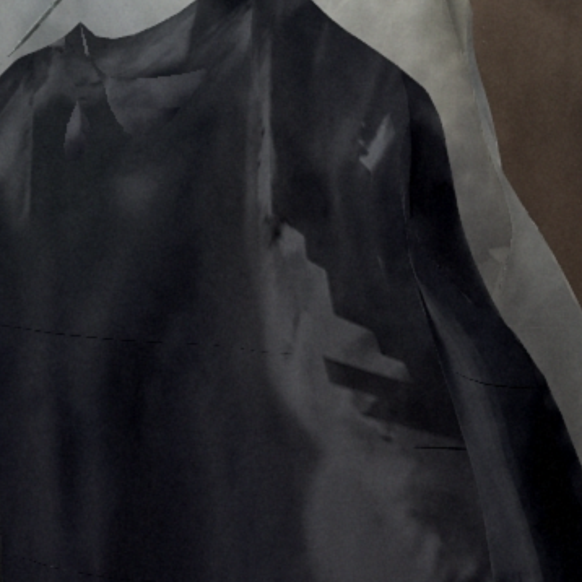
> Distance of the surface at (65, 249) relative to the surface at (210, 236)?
0.11 metres
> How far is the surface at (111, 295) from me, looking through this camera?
2.32 metres
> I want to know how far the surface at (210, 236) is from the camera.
2.26 metres
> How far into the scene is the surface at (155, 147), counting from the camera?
2.29 metres
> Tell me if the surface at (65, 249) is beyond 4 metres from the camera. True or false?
false
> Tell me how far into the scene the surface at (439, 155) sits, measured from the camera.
2.14 metres
